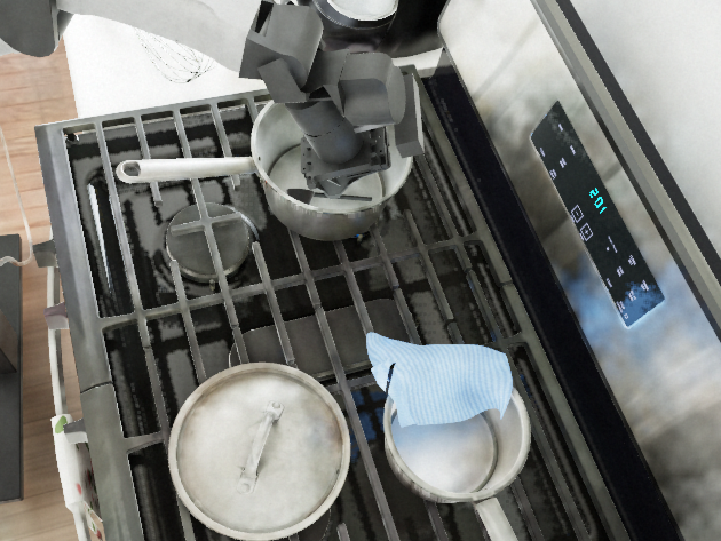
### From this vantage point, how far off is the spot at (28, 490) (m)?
About 1.686 m.

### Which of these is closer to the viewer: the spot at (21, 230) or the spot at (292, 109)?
The spot at (292, 109).

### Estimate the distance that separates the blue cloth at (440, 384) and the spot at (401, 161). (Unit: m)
About 0.292 m.

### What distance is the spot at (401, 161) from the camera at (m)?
About 0.966 m.

